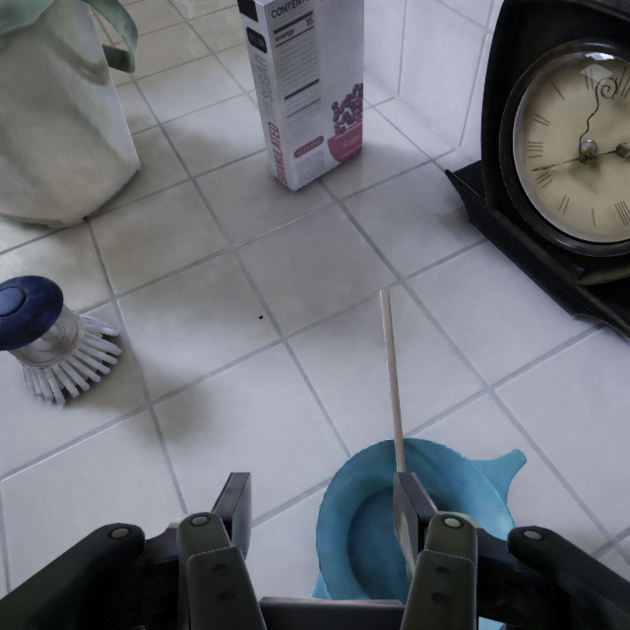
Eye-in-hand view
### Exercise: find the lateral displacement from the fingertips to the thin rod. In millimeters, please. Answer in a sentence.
The lateral shift required before the jaws line up with the thin rod is 36 mm right.

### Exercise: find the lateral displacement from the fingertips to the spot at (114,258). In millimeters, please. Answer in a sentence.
The lateral shift required before the jaws line up with the spot at (114,258) is 190 mm left.

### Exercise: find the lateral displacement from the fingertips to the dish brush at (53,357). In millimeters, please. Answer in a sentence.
The lateral shift required before the jaws line up with the dish brush at (53,357) is 189 mm left.

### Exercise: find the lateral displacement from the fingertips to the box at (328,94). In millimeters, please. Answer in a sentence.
The lateral shift required before the jaws line up with the box is 8 mm right.

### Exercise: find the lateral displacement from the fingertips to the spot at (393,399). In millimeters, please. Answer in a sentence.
The lateral shift required before the jaws line up with the spot at (393,399) is 38 mm right.

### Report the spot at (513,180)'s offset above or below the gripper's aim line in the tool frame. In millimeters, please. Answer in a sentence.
The up/down move of the end effector in its own frame that lines it up with the spot at (513,180) is 167 mm up.

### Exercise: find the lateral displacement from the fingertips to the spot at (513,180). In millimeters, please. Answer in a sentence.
The lateral shift required before the jaws line up with the spot at (513,180) is 151 mm right.

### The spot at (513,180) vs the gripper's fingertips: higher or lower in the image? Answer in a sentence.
In the image, the spot at (513,180) appears higher than the gripper's fingertips.

